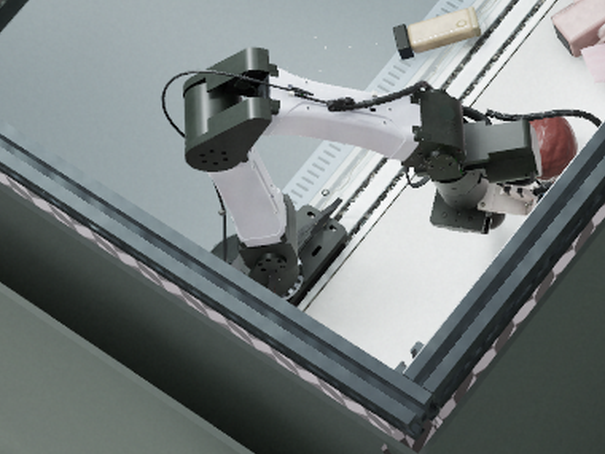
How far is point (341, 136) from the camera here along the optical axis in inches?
129.20

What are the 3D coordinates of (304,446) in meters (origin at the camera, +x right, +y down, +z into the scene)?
(0.002, 0.177, 2.421)

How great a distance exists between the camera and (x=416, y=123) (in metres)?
3.290

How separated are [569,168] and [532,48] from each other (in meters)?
1.472

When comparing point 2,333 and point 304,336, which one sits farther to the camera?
point 2,333

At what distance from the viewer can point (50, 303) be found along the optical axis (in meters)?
2.659

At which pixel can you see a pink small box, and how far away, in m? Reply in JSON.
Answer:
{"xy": [580, 19], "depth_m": 3.651}

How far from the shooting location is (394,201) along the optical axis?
11.977 feet

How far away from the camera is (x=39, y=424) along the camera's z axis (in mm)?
2794

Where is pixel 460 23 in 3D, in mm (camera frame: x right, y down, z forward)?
(195, -251, 3712)

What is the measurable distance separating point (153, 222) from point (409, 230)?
1.331 m

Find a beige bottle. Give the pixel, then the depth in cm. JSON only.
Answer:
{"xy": [460, 27], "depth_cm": 370.8}

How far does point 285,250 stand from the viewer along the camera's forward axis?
3.480 metres

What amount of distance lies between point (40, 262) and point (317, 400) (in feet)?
1.248

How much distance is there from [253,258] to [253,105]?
0.328 meters

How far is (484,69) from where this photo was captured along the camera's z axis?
3.712m

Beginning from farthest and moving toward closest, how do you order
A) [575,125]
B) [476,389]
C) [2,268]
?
[575,125] → [2,268] → [476,389]

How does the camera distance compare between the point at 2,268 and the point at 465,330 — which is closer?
the point at 465,330

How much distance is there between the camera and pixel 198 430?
89.41 inches
